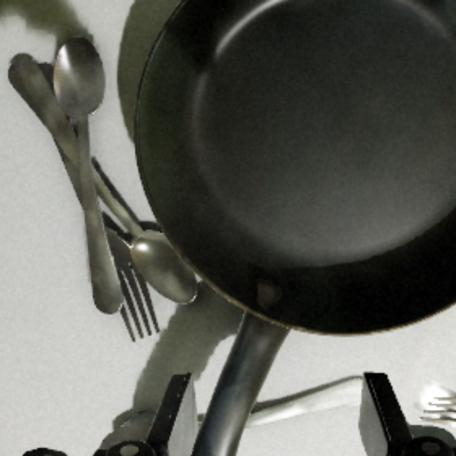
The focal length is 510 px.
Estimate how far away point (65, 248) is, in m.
0.282
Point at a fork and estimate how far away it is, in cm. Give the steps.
Location: (119, 254)
Endpoints: (116, 232), (150, 335)
Size in pixels = sqrt((150 - 116)**2 + (335 - 232)**2) = 108 px
True size ~ 6.2 cm
Depth = focal length * true size / size in pixels = 510 * 6.2 / 108 = 29.3 cm
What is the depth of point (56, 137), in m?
0.249
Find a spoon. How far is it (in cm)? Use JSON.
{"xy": [70, 87], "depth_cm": 24.4}
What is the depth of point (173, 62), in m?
0.223
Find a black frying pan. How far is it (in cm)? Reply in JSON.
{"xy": [362, 142], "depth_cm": 25.4}
